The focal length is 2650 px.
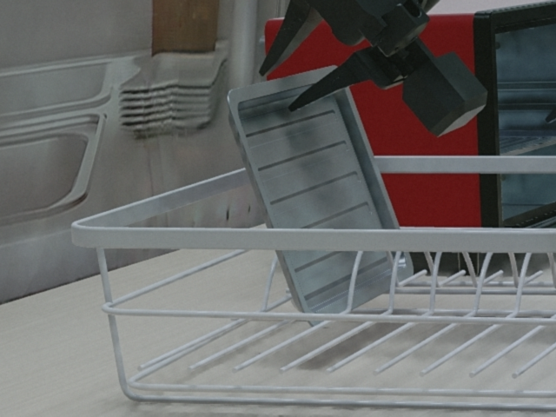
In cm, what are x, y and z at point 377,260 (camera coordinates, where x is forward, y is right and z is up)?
(174.7, 6.6, -3.4)

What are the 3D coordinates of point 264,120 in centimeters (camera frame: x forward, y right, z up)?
(164.3, -0.8, 5.5)

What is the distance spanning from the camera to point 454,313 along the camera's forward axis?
69.46 inches

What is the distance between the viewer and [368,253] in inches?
68.36

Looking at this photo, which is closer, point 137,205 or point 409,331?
point 137,205

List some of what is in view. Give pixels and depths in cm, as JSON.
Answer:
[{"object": "white wire rack", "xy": [452, 238], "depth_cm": 139.5}]

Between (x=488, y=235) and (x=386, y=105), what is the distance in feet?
1.854

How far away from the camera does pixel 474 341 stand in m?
1.513

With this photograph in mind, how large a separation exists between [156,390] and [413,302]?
0.399 metres

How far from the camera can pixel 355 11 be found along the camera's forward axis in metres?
1.565

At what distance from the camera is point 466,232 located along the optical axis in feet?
4.566

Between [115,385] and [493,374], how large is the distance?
0.222m

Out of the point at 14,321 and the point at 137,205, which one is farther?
the point at 14,321

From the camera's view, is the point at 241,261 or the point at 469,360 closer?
the point at 469,360

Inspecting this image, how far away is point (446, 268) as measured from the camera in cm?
198.8

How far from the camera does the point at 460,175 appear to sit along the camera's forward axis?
6.324ft

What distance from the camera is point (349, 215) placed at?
1.730 m

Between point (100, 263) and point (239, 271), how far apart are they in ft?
1.711
